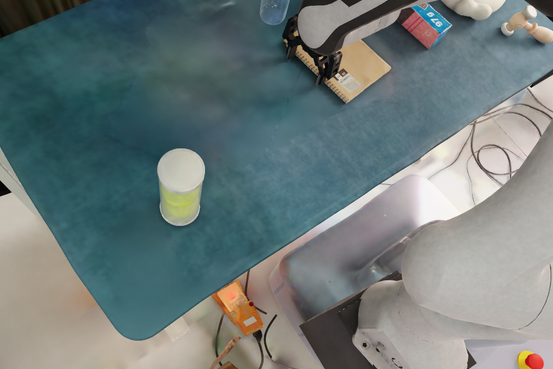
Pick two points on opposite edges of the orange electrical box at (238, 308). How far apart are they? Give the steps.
Actual size ~ 21.3 cm
Opposite edges: (224, 287), (260, 341)
Size in pixels = sqrt((260 - 224)**2 + (341 - 287)**2) = 65 px
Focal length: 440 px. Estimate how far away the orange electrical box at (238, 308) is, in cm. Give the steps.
Distance from the camera = focal length * actual size / size in pixels = 440 * 21.3 / 65 = 144.2 cm
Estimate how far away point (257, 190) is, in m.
0.896
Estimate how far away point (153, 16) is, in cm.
101.6
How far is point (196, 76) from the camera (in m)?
0.973
